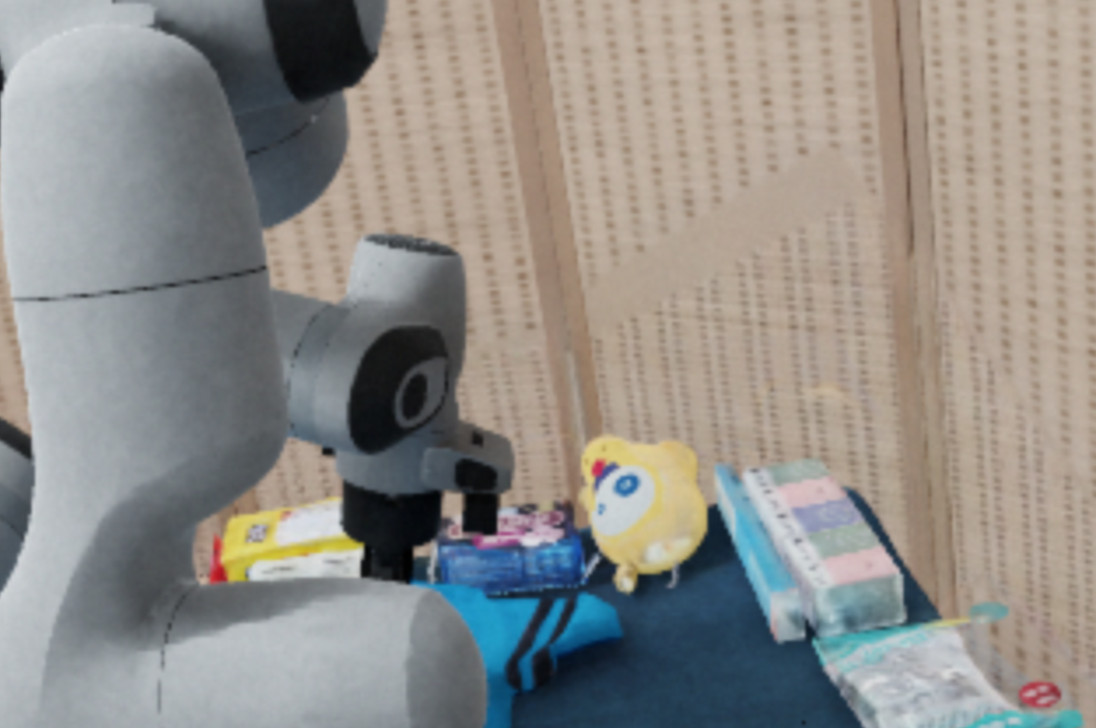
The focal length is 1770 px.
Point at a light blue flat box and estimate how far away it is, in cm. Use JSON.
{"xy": [786, 617], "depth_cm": 148.0}
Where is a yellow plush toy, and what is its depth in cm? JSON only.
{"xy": [670, 519], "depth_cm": 159.3}
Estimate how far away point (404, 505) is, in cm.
127.7
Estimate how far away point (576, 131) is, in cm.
211.8
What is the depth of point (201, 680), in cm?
75.8
